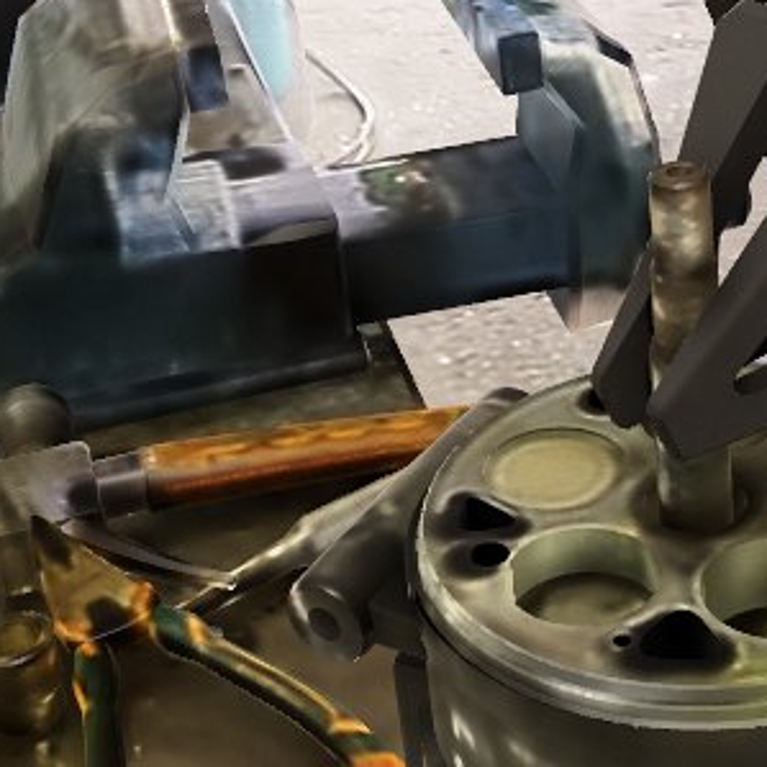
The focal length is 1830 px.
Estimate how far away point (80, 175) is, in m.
0.619
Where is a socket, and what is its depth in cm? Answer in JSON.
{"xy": [24, 657], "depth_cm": 51.0}
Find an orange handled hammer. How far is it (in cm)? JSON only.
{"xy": [85, 496], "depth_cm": 57.6}
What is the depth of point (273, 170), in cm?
71.1
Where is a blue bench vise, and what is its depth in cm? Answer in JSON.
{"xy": [83, 286], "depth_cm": 64.8}
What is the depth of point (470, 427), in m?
0.395
